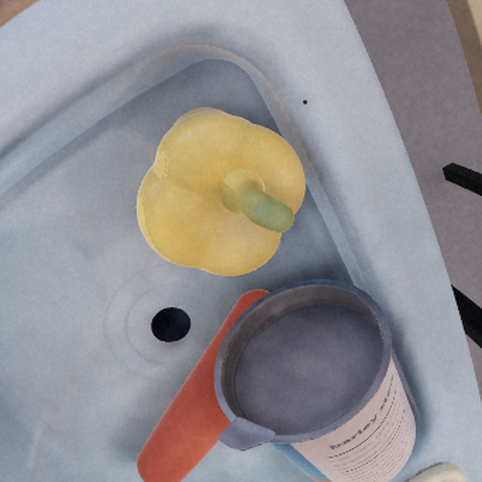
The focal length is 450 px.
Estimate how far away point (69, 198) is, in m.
0.155
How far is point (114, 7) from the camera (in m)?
0.087
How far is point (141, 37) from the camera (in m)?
0.093
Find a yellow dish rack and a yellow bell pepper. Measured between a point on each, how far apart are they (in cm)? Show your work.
Yellow dish rack: pixel (431, 481), depth ~ 20.2 cm
Yellow bell pepper: pixel (189, 193), depth ~ 11.8 cm
Difference in the image plane ~ 15.6 cm
Depth difference = 20.2 - 11.8 = 8.4 cm
Straight-line distance = sqrt(difference in the image plane**2 + depth difference**2) = sqrt(15.6**2 + 8.4**2) = 17.7 cm
